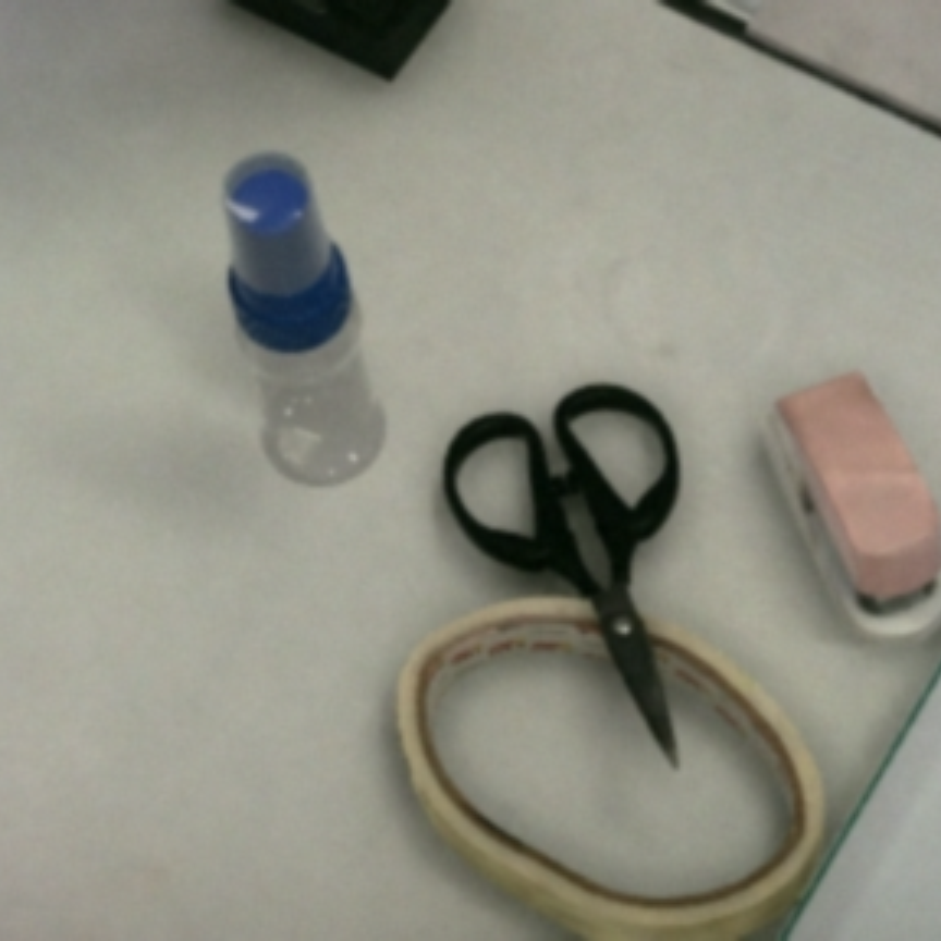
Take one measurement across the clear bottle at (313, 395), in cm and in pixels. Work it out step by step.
Real size: about 2.8 cm
Edges: (261, 408), (371, 382)
Size in pixels = sqrt((371 - 261)^2 + (408 - 382)^2) = 113 px
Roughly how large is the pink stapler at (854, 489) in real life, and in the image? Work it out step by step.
Real size: about 6.8 cm
Edges: (808, 389), (924, 639)
Size in pixels = sqrt((924 - 808)^2 + (639 - 389)^2) = 276 px
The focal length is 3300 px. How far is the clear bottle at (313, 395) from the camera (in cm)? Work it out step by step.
Depth = focal length * real size / size in pixels = 3300 * 2.8 / 113 = 81.8 cm
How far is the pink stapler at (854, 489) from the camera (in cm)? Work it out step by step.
Depth = focal length * real size / size in pixels = 3300 * 6.8 / 276 = 81.3 cm
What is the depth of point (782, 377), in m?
0.849
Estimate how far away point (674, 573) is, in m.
0.824
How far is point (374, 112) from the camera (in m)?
0.889
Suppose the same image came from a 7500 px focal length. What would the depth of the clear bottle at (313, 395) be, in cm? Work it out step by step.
Depth = focal length * real size / size in pixels = 7500 * 2.8 / 113 = 185.8 cm
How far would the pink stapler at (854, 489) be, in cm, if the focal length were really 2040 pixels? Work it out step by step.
Depth = focal length * real size / size in pixels = 2040 * 6.8 / 276 = 50.3 cm
